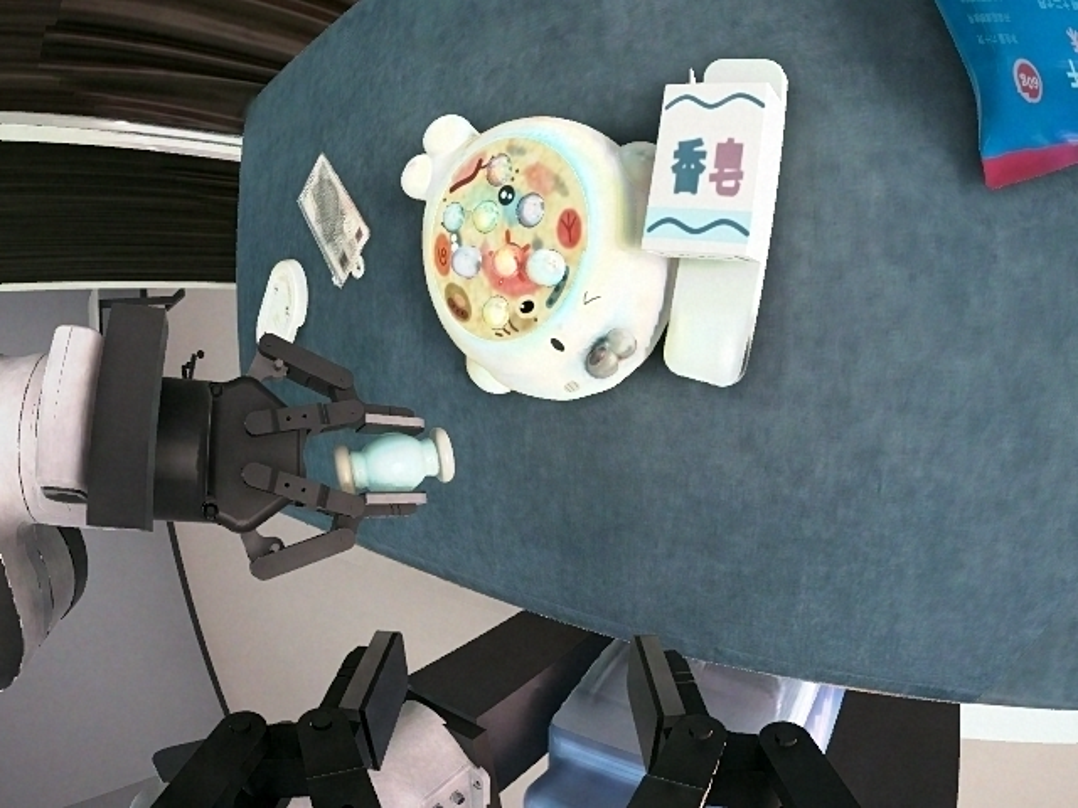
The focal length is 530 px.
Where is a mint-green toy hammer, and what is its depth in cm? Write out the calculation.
Location: (408, 467)
Opposite edges: (335, 468), (452, 456)
Size in the image = √((452 - 335)² + (468 - 456)²) = 118 px
Physical size ≈ 6.9 cm
Depth = focal length × physical size / size in the image = 530 × 6.9 / 118 = 31.0 cm
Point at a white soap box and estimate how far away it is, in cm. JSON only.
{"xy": [730, 170], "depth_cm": 24.6}
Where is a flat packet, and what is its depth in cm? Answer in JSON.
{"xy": [342, 238], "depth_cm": 56.1}
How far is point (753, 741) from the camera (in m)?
0.096
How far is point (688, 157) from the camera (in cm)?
25.9
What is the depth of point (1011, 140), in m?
0.178
